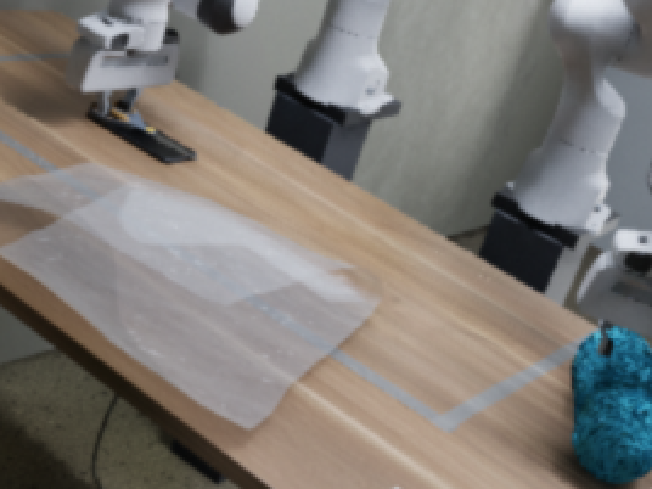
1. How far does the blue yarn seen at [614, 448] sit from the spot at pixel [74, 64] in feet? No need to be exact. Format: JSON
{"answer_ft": 3}
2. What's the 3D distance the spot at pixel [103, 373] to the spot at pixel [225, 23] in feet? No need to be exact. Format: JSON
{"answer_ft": 2}
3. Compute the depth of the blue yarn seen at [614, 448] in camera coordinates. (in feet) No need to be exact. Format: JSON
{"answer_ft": 4}
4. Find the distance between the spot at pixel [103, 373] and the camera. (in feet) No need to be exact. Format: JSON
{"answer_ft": 4}
